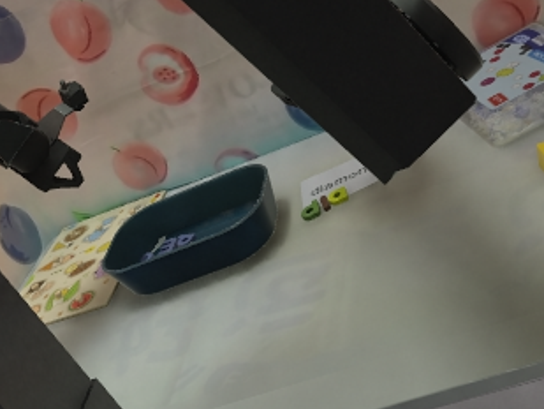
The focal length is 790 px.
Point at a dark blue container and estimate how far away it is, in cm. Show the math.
Location: (245, 207)
Edges: (103, 271), (276, 200)
Apparent size = sqrt((276 - 103)^2 + (271 - 200)^2) = 187 px
Real size: about 24.9 cm
Depth = focal length * real size / apparent size = 790 * 24.9 / 187 = 105.2 cm
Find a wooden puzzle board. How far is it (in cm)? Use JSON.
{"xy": [87, 249], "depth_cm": 127.2}
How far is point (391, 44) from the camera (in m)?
0.48
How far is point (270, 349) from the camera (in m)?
0.83
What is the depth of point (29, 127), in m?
0.95
